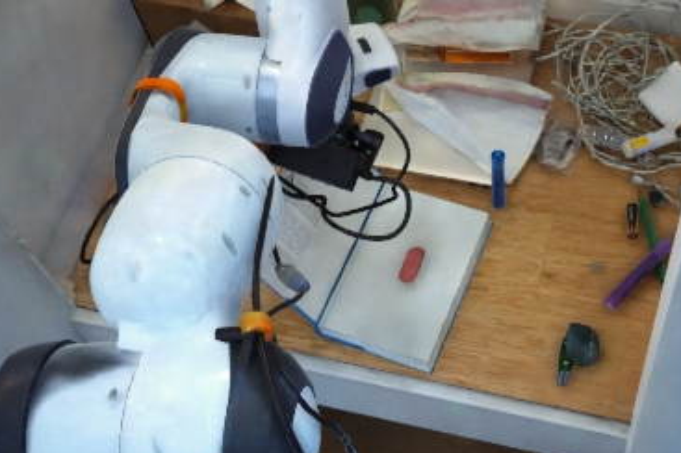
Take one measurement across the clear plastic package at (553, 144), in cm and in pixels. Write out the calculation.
Physical size ~ 5.6 cm
Edge pixels: (538, 137), (574, 155)
Size in the image = sqrt((574 - 538)**2 + (155 - 137)**2) = 40 px
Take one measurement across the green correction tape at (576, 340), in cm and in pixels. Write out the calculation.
Physical size ~ 4.4 cm
Edge pixels: (560, 352), (595, 361)
Size in the image = sqrt((595 - 560)**2 + (361 - 352)**2) = 36 px
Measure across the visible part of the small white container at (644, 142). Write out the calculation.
Physical size ~ 6.1 cm
Edge pixels: (623, 151), (666, 135)
Size in the image = sqrt((666 - 623)**2 + (151 - 135)**2) = 46 px
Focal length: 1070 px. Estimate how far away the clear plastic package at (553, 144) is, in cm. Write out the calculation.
Distance from the camera = focal length * physical size / size in the image = 1070 * 5.6 / 40 = 149.8 cm
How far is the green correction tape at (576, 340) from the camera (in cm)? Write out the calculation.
Distance from the camera = focal length * physical size / size in the image = 1070 * 4.4 / 36 = 130.8 cm
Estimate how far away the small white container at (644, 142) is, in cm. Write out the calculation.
Distance from the camera = focal length * physical size / size in the image = 1070 * 6.1 / 46 = 141.9 cm
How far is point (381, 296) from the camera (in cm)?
137.3
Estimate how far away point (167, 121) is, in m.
0.824
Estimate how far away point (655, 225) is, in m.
1.426
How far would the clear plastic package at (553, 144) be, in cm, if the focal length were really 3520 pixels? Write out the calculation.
Distance from the camera = focal length * physical size / size in the image = 3520 * 5.6 / 40 = 492.8 cm
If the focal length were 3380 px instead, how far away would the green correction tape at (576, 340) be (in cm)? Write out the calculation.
Distance from the camera = focal length * physical size / size in the image = 3380 * 4.4 / 36 = 413.1 cm
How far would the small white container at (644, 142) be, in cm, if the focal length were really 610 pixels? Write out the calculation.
Distance from the camera = focal length * physical size / size in the image = 610 * 6.1 / 46 = 80.9 cm
